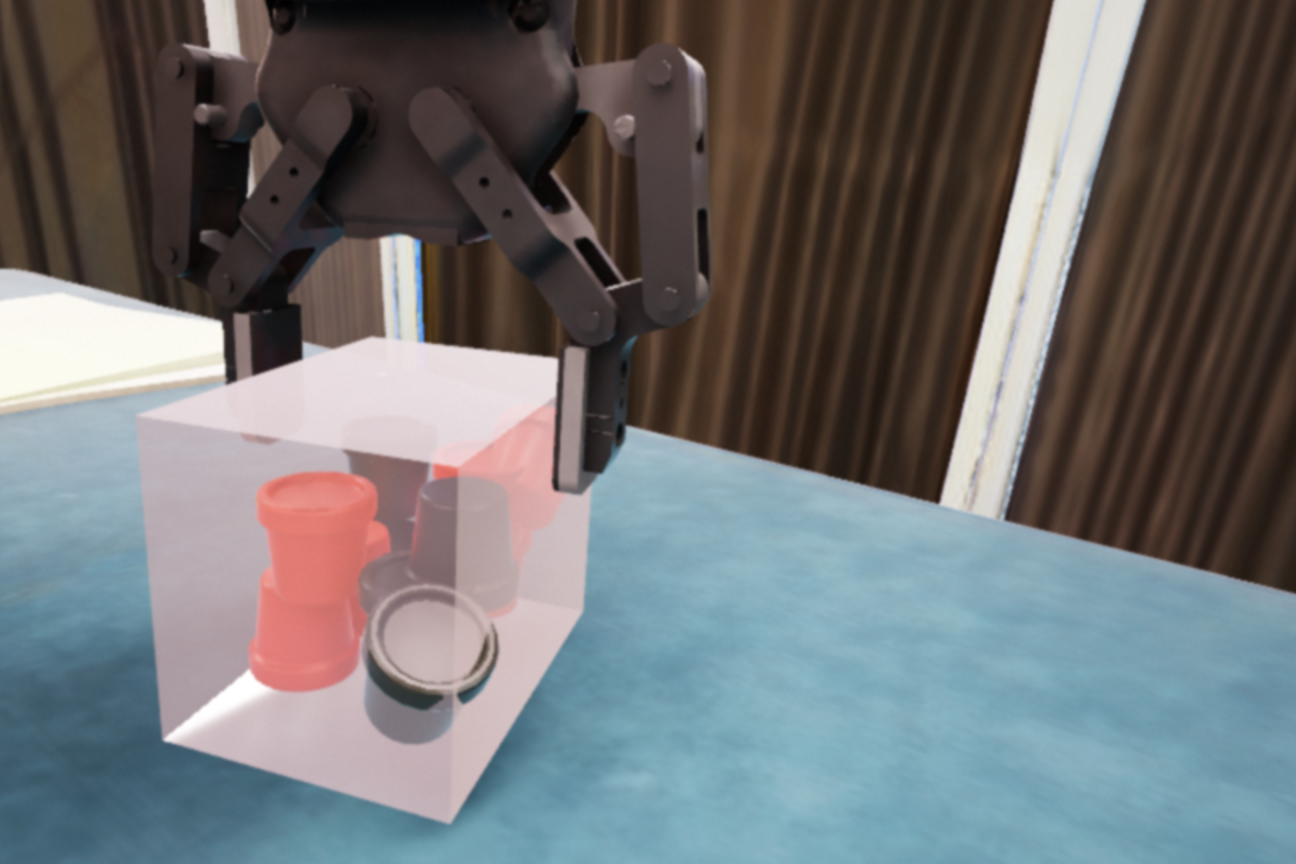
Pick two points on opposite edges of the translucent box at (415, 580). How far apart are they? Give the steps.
Actual span ≈ 12.4 cm
Endpoints: (150, 602), (585, 566)
Span in the image = √((585 - 150)² + (602 - 566)²) = 436 px
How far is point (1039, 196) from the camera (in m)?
0.671
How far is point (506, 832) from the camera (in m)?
0.200
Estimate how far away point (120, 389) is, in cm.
52.9
